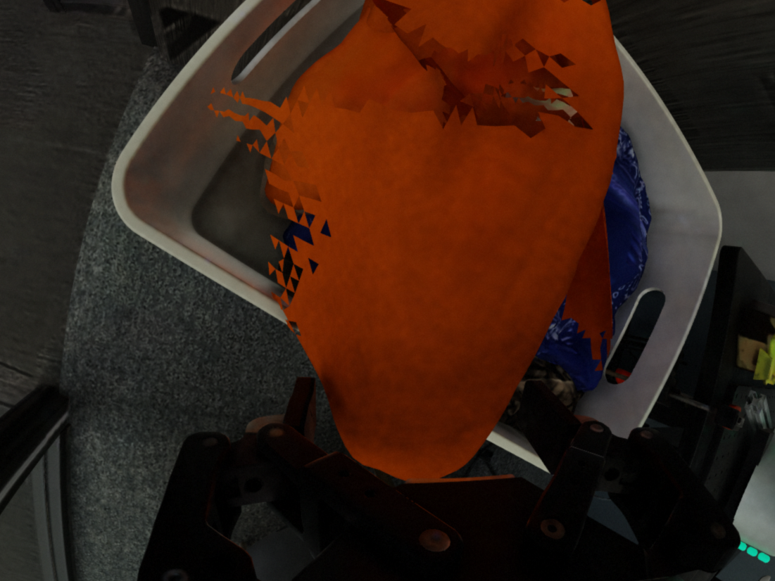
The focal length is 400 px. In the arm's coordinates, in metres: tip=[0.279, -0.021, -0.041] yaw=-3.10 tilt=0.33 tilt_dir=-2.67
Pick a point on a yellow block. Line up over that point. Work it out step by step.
Yellow block: pixel (762, 337)
Where the gripper would land: (372, 354)
Gap right in the picture ≈ 0.415 m
Gap up in the picture ≈ 0.016 m
Picture right, in the arm's axes = (cos(yaw), sin(yaw)) = (cos(-3.10), sin(-3.10)) = (-0.999, -0.042)
Picture up, in the arm's axes = (-sin(yaw), cos(yaw)) = (0.042, -0.999)
Move = gap right · picture right + gap up · picture up = 0.415 · (-0.999, -0.042) + 0.016 · (0.042, -0.999) = (-0.414, -0.033) m
Target = tip + move = (0.279, -0.021) + (-0.414, -0.033) = (-0.135, -0.054) m
Length of the move = √((-0.414)² + (-0.033)²) = 0.415 m
Lined up before moving (within 0.02 m)? 0.415 ≥ 0.02, so no
